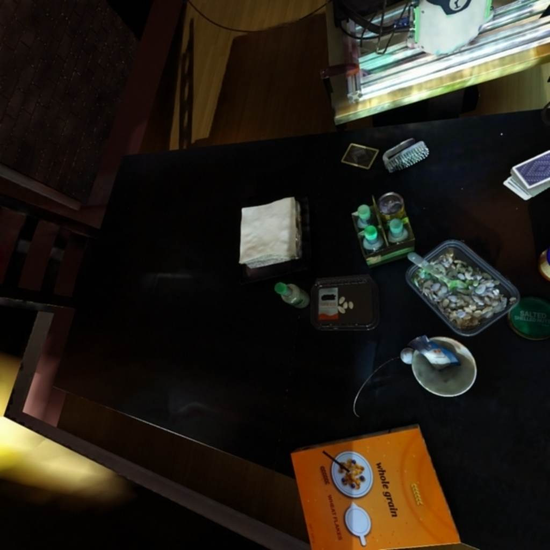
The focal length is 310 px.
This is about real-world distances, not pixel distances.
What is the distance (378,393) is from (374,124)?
4.203 ft

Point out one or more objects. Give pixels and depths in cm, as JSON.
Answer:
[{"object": "scrub brush", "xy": [413, 151], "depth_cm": 77.6}, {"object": "clear plastic container", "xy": [329, 287], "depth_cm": 81.1}, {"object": "chair", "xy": [9, 280], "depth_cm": 124.8}]

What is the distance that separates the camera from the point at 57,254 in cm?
139.4

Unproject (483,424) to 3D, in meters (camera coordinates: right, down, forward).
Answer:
(0.422, 0.302, 0.620)

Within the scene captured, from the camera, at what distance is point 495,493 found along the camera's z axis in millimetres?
588

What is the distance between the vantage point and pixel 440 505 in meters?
0.573

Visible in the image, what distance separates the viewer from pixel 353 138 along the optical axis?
0.897m

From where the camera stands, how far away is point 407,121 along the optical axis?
1451mm

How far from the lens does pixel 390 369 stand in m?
0.710

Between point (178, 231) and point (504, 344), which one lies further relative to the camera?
point (178, 231)

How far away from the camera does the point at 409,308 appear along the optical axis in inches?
28.62

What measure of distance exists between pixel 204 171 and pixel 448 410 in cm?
101.1

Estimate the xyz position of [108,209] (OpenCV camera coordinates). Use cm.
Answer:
(-68.8, -26.9, 126.3)

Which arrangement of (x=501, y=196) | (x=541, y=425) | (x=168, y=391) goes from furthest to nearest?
1. (x=168, y=391)
2. (x=501, y=196)
3. (x=541, y=425)

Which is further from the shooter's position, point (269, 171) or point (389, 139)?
point (269, 171)

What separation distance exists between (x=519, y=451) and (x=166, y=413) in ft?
2.828

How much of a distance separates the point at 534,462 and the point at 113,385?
3.683ft

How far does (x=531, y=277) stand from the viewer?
2.128 feet
